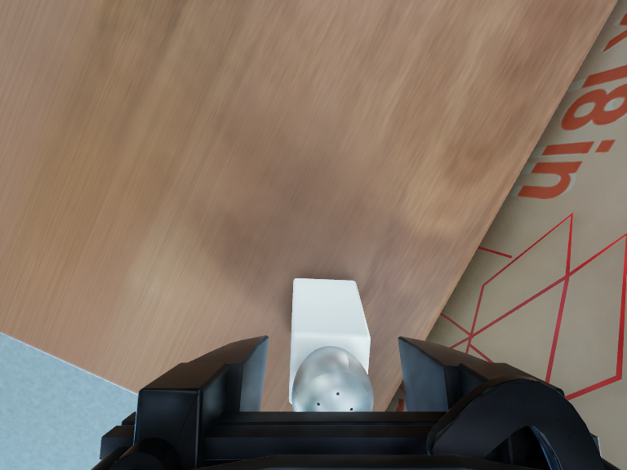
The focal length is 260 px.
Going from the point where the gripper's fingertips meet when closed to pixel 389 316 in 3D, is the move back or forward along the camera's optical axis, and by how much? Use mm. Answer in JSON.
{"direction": "forward", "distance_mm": 47}

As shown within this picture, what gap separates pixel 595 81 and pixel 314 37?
0.15 metres

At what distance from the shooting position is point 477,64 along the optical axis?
0.432 ft

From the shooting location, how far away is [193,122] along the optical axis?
134mm

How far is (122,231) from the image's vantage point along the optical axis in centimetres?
14.0

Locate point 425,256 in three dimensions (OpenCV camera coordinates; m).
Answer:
(0.062, 0.012, 0.143)

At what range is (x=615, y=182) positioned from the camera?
0.364ft

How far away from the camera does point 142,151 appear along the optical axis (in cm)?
13.6

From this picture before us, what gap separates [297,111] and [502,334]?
15.1 cm

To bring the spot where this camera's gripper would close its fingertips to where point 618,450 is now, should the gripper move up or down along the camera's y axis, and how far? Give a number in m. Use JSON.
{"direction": "down", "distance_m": 0.018}

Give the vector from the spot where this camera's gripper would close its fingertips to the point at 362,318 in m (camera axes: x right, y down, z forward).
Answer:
(0.012, -0.017, 0.003)

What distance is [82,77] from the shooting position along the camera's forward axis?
0.13 metres

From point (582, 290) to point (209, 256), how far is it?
0.17 metres

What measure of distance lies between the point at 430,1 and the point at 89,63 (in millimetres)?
175

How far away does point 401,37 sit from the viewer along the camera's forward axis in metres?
0.13

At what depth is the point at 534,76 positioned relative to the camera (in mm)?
133

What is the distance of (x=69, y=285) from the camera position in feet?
0.47

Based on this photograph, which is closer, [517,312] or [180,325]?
[517,312]

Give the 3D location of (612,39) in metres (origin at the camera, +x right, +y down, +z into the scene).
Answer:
(0.160, -0.105, 0.138)

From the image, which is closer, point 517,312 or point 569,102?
point 517,312

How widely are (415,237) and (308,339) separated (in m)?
0.09

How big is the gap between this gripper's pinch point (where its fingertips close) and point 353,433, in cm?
4.8

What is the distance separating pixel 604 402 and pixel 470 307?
0.197 feet

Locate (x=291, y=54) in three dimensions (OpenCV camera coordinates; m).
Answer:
(-0.011, -0.092, 0.131)
